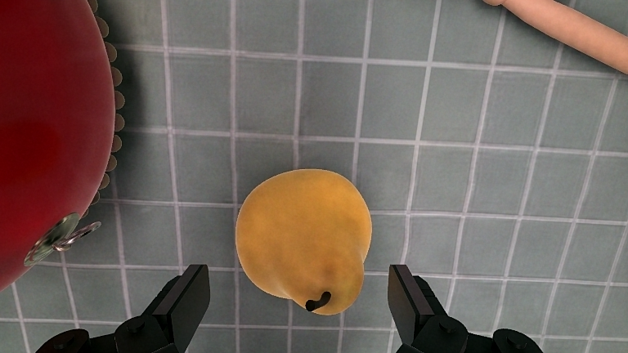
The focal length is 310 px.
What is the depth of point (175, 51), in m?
0.18
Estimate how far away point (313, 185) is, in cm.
15.9
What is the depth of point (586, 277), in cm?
22.7
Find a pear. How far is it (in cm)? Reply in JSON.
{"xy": [292, 243], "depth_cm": 13.3}
